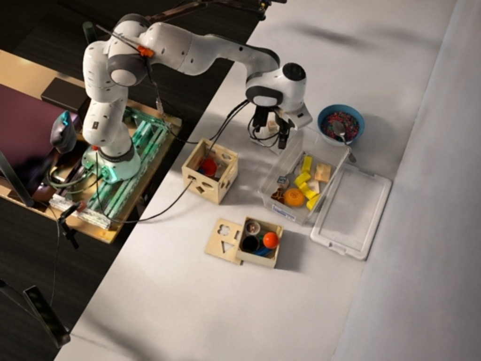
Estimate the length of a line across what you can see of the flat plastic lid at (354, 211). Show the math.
Physical size ≈ 19.7 cm
Edges: (324, 201), (379, 221)
Size in the image = sqrt((379 - 324)^2 + (221 - 201)^2) = 59 px
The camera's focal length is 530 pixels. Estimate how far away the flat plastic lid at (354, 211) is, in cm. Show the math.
Distance from the camera = focal length * physical size / size in the image = 530 * 19.7 / 59 = 177.0 cm
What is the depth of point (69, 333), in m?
2.68
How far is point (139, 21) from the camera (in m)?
1.49
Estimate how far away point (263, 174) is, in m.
1.94
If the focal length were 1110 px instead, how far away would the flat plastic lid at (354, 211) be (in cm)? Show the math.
Distance from the camera = focal length * physical size / size in the image = 1110 * 19.7 / 59 = 370.6 cm
